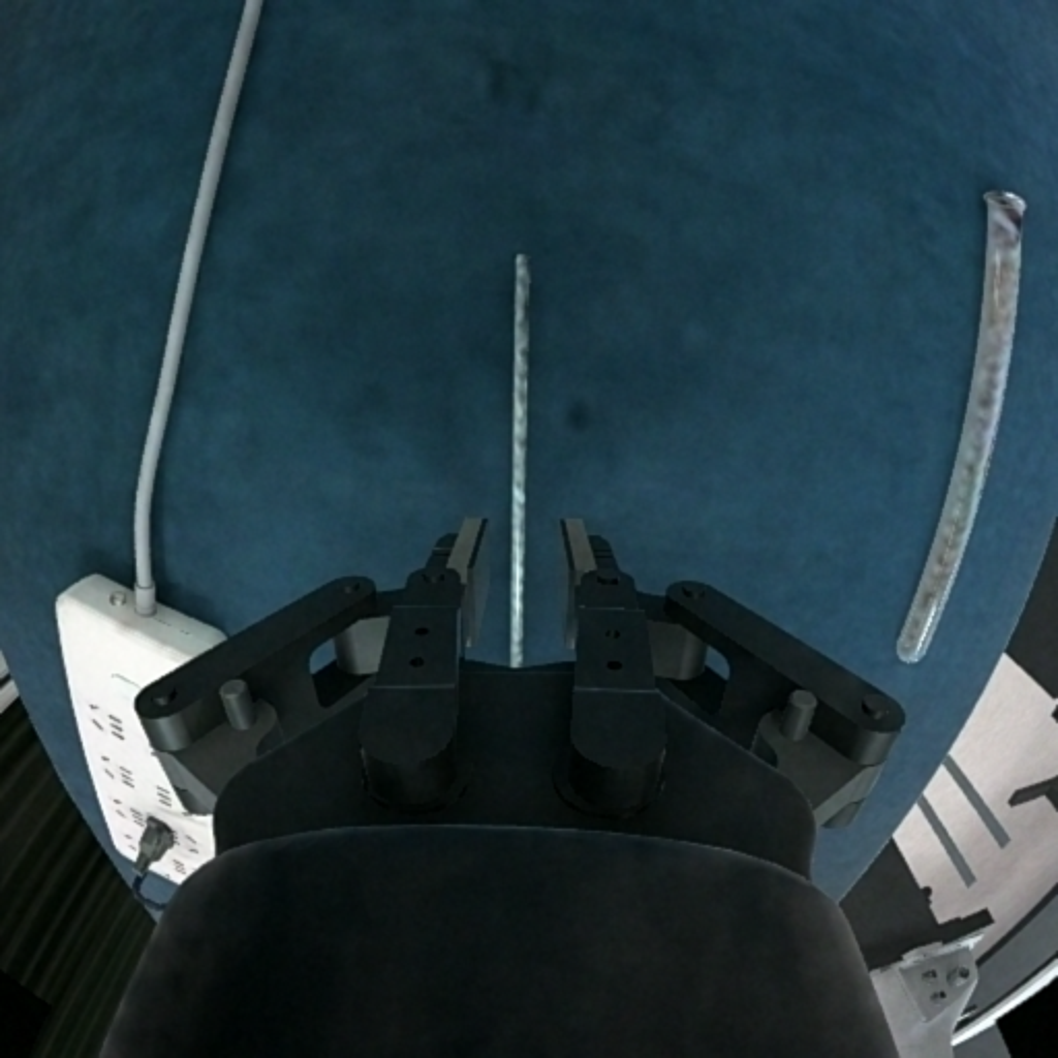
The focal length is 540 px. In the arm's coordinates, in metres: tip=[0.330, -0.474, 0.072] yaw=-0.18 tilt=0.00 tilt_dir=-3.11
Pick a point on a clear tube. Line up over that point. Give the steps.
Clear tube: at (988, 366)
Where the gripper would land: (525, 515)
Offset right in the image: about 0.180 m
Offset up in the image: about 0.071 m
Image right, in the arm's axes = (cos(yaw), sin(yaw)) = (cos(-0.18), sin(-0.18)) = (0.984, -0.179)
Image up, in the arm's axes = (-sin(yaw), cos(yaw)) = (0.179, 0.984)
Move = offset right * image right + offset up * image up = 0.180 * (0.984, -0.179) + 0.071 * (0.179, 0.984) = (0.190, 0.038) m
Goal = tip + move = (0.330, -0.474) + (0.190, 0.038) = (0.520, -0.436) m
Distance to move = sqrt(0.190^2 + 0.038^2) = 0.194 m
Lined up already (within 0.02 m)? 0.194 >= 0.02, so no
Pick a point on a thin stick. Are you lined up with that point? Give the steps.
Thin stick: at (519, 385)
Where the gripper would land: (525, 515)
Offset right in the image: about -0.002 m
Offset up in the image: about 0.046 m
Image right, in the arm's axes = (cos(yaw), sin(yaw)) = (cos(-0.18), sin(-0.18)) = (0.984, -0.179)
Image up, in the arm's axes = (-sin(yaw), cos(yaw)) = (0.179, 0.984)
Move = offset right * image right + offset up * image up = -0.002 * (0.984, -0.179) + 0.046 * (0.179, 0.984) = (0.006, 0.046) m
Goal = tip + move = (0.330, -0.474) + (0.006, 0.046) = (0.336, -0.428) m
Distance to move = sqrt(0.006^2 + 0.046^2) = 0.046 m
Lined up (within 0.02 m)? 0.046 >= 0.02, so no
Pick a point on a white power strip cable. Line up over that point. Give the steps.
White power strip cable: at (153, 455)
Where the gripper would land: (525, 515)
Offset right in the image: about -0.144 m
Offset up in the image: about 0.027 m
Image right, in the arm's axes = (cos(yaw), sin(yaw)) = (cos(-0.18), sin(-0.18)) = (0.984, -0.179)
Image up, in the arm's axes = (-sin(yaw), cos(yaw)) = (0.179, 0.984)
Move = offset right * image right + offset up * image up = -0.144 * (0.984, -0.179) + 0.027 * (0.179, 0.984) = (-0.137, 0.052) m
Goal = tip + move = (0.330, -0.474) + (-0.137, 0.052) = (0.193, -0.422) m
Distance to move = sqrt((-0.137)^2 + 0.052^2) = 0.147 m
Lined up already (within 0.02 m)? 0.147 >= 0.02, so no
